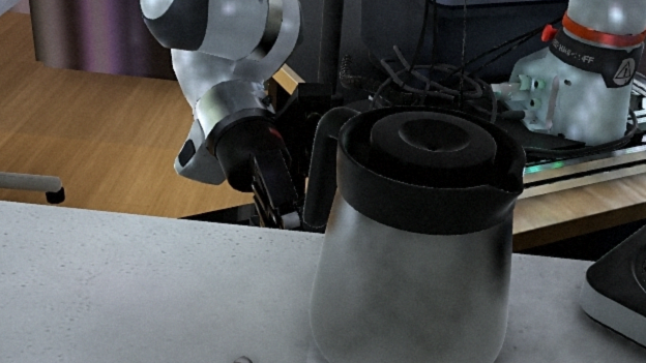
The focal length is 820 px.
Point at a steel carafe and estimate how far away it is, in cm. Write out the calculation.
Position in the image: (414, 251)
Edge pixels: (323, 239), (511, 262)
Apparent span = √((511 − 323)² + (262 − 239)²) = 189 px
True span ≈ 13.7 cm
Depth = focal length × true span / apparent span = 820 × 13.7 / 189 = 59.4 cm
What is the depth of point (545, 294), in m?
0.742
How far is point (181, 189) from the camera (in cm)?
260.2
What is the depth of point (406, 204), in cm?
52.8
